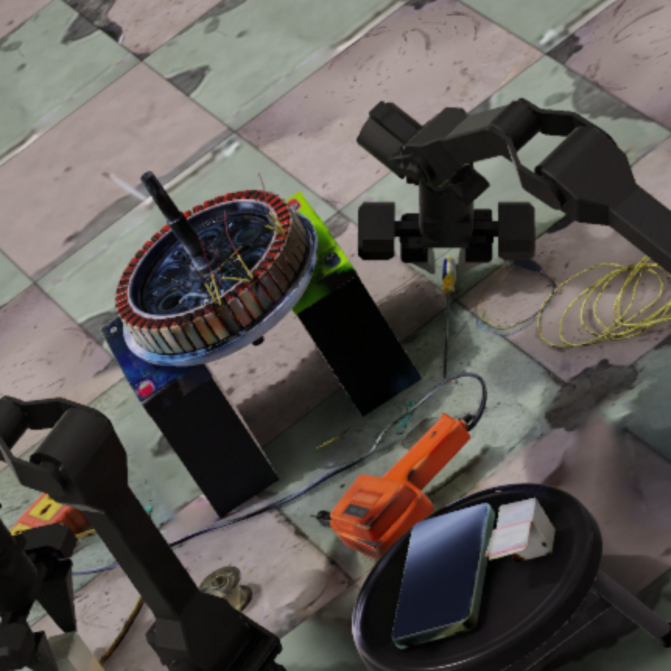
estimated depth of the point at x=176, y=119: 476 centimeters
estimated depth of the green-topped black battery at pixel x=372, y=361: 404 centimeters
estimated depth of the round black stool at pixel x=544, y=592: 349 centimeters
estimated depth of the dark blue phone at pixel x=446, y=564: 357 centimeters
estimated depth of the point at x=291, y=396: 416 centimeters
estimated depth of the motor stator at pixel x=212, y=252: 401 centimeters
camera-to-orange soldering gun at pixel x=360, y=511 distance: 382 centimeters
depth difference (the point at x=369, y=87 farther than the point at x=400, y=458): 61 centimeters
